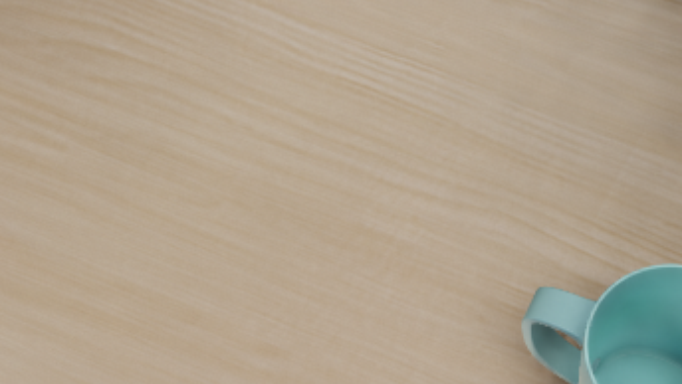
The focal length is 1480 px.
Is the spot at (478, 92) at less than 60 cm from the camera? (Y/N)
N

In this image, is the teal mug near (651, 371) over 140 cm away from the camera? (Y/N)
N

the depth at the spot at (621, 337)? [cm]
about 79.0 cm

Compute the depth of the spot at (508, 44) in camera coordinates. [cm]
about 89.4 cm

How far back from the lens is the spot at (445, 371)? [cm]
about 80.8 cm

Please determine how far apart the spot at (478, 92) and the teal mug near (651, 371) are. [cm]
about 19.6 cm

